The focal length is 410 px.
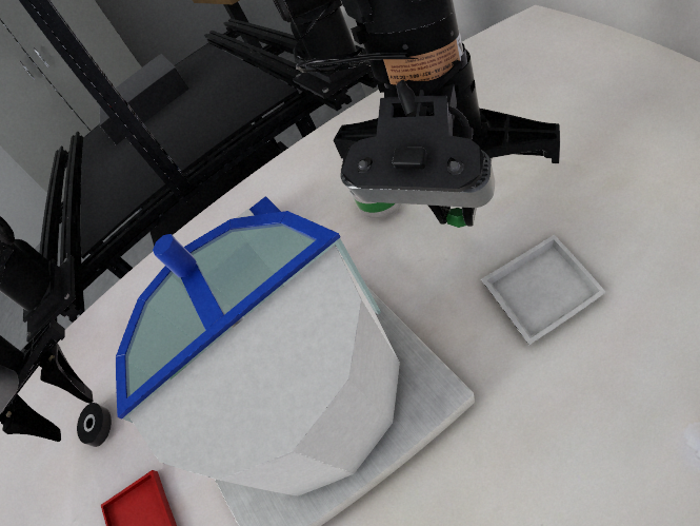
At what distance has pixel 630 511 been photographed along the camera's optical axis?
0.668 ft

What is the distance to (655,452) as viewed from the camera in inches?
8.64

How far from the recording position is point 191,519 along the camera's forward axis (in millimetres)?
303

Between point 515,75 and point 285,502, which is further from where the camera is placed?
point 515,75

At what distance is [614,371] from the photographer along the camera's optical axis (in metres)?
0.27

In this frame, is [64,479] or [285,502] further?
[64,479]

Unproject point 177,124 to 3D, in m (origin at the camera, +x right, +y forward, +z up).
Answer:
(-0.364, 0.783, 0.295)

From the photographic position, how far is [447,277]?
36.6cm

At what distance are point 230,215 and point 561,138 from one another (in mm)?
426

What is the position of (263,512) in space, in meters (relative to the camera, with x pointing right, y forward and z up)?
(-0.066, 0.270, -0.192)

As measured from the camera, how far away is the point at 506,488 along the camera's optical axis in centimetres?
24.8

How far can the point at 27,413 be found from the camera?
335mm

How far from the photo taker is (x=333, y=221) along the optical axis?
0.45 m

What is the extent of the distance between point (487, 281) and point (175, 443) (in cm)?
27.4

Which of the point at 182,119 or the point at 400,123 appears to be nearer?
the point at 400,123

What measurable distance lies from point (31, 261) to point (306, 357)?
531 mm

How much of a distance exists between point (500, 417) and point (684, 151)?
374mm
